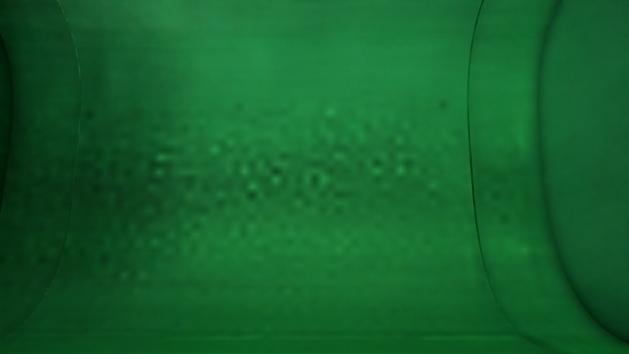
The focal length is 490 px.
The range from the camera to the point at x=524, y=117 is 10.5cm.
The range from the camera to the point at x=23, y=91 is 10.8cm.
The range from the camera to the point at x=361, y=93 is 10.6cm.
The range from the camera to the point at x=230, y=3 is 10.2cm.
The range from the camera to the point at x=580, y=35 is 9.6cm.
